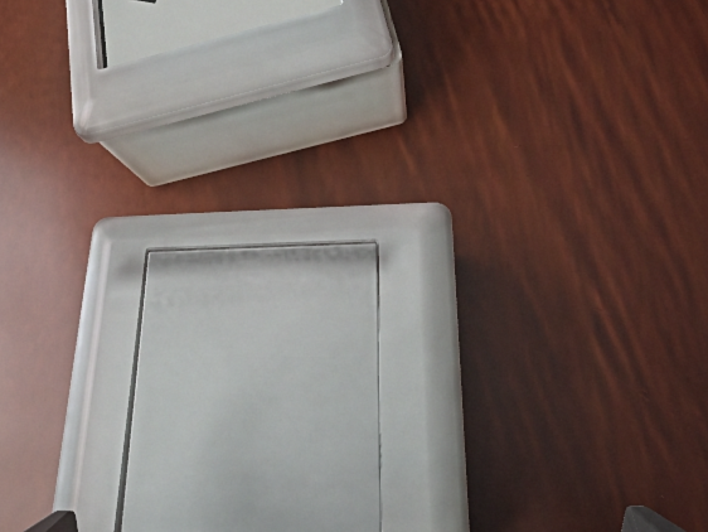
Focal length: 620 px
Q: How much distance separates the camera from the spot at pixel [195, 526]? [centimeters]
A: 12.4
Q: Figure out the distance from the fingertips to the spot at pixel [704, 427]. [centimeters]
A: 10.4
Q: side-to-side offset of the spot at pixel [195, 526] from fingertips
[centimeters] Use signs: + is right.
A: -3.1
